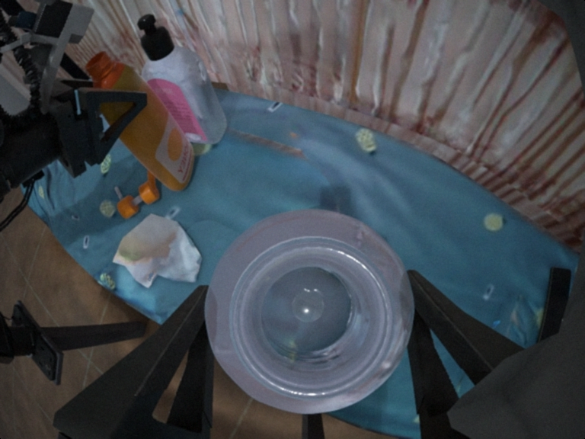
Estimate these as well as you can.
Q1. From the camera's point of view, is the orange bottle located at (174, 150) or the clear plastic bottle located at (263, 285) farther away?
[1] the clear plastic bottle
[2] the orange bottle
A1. 2

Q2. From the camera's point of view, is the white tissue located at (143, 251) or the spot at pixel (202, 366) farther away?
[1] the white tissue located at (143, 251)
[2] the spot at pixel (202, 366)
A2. 1

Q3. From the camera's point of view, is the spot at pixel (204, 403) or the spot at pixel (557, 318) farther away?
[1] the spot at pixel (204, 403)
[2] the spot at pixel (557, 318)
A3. 2

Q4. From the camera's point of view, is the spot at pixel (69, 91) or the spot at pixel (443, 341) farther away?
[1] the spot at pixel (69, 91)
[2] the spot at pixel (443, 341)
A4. 1

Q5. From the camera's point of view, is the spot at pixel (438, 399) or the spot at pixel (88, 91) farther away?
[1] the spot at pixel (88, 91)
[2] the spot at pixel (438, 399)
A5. 1

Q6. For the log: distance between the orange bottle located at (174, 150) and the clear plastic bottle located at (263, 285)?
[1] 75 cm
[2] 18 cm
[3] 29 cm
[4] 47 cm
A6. 3

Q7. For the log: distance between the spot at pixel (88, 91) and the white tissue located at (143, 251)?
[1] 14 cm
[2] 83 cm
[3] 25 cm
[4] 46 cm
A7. 3

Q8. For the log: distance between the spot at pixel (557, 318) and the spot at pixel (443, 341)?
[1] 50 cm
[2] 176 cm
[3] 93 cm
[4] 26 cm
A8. 1

